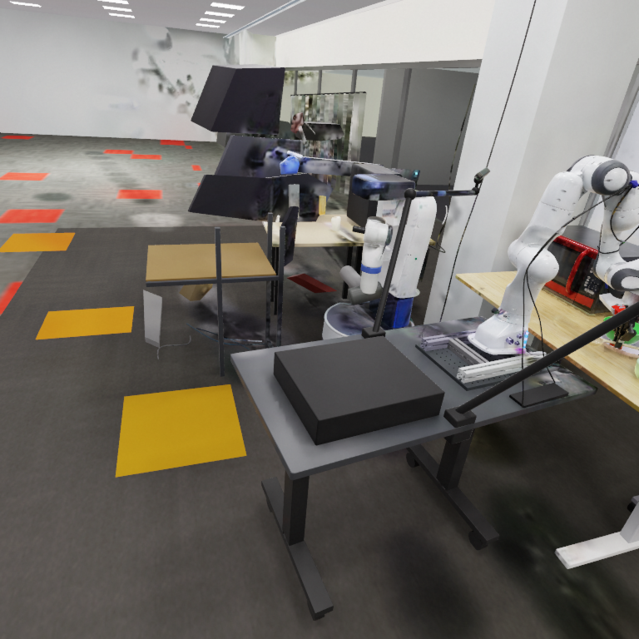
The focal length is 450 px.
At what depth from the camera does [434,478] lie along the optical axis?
2.05 meters

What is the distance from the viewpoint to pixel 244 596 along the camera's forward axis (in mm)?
1634

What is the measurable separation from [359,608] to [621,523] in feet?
4.33

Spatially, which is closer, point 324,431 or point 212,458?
point 324,431

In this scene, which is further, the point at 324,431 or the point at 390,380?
the point at 390,380

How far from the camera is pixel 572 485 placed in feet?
7.34

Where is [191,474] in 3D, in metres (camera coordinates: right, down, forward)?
(-0.607, 0.738, 2.117)

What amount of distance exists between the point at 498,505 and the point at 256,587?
3.823 ft

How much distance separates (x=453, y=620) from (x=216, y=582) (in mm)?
882

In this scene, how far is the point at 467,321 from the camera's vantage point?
200.5cm

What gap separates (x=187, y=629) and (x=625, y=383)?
1.76 meters

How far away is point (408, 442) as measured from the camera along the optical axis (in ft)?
4.14

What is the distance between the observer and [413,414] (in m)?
1.32

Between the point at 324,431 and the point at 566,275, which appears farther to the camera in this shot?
the point at 566,275

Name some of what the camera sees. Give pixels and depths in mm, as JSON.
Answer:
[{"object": "black rectangular box", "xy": [353, 404], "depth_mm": 1244}]

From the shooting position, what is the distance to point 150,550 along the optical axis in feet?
5.80

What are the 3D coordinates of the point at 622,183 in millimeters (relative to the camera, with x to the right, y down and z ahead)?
(919, -412, 1349)

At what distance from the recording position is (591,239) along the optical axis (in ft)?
7.17
